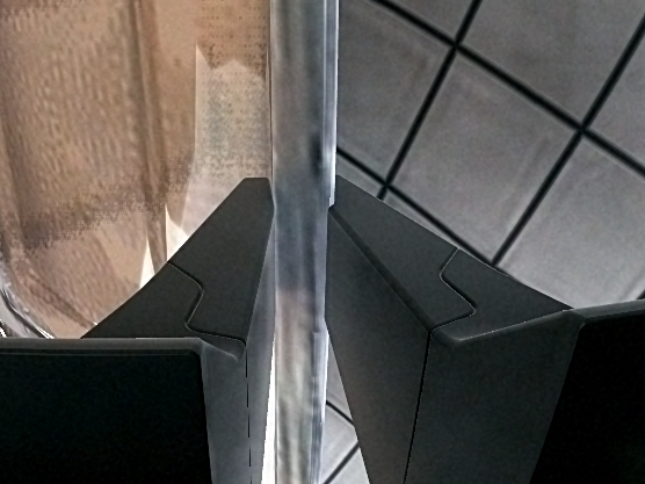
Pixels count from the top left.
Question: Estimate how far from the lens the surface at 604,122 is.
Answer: 0.158 metres

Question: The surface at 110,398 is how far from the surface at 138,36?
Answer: 0.106 metres

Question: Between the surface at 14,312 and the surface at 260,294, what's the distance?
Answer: 0.184 metres

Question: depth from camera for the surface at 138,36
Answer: 0.129 metres

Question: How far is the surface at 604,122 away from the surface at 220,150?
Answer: 0.092 metres

